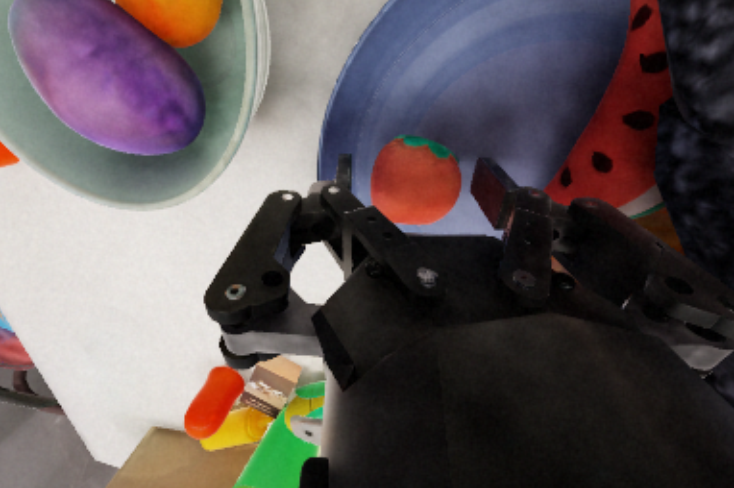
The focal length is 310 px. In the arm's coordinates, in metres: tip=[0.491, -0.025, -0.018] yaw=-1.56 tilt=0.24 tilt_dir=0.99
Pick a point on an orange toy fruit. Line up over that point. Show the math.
Orange toy fruit: at (168, 0)
Going straight down, the gripper lands at: (413, 153)
Error right in the picture: about -0.119 m
Error up in the picture: about 0.076 m
Picture right, in the arm's axes = (cos(yaw), sin(yaw)) = (cos(-1.56), sin(-1.56)) = (0.011, -1.000)
Picture up, in the arm's axes = (-sin(yaw), cos(yaw)) = (1.000, 0.011)
Move = error right * picture right + error up * picture up = -0.119 * (0.011, -1.000) + 0.076 * (1.000, 0.011) = (0.075, 0.120) m
New position = tip + move = (0.491, -0.025) + (0.075, 0.120) = (0.566, 0.095) m
Distance to move = sqrt(0.075^2 + 0.120^2) = 0.142 m
Lined up before moving (within 0.02 m)? 0.142 >= 0.02, so no
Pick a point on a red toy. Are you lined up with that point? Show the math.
Red toy: at (216, 385)
Going straight down, the gripper lands at: (413, 153)
Error right in the picture: about -0.182 m
Error up in the picture: about -0.268 m
Picture right, in the arm's axes = (cos(yaw), sin(yaw)) = (cos(-1.56), sin(-1.56)) = (0.011, -1.000)
Picture up, in the arm's axes = (-sin(yaw), cos(yaw)) = (1.000, 0.011)
Move = error right * picture right + error up * picture up = -0.182 * (0.011, -1.000) + (-0.268) * (1.000, 0.011) = (-0.270, 0.179) m
New position = tip + move = (0.491, -0.025) + (-0.270, 0.179) = (0.221, 0.154) m
Distance to move = sqrt((-0.270)^2 + 0.179^2) = 0.324 m
Lined up (within 0.02 m)? 0.324 >= 0.02, so no
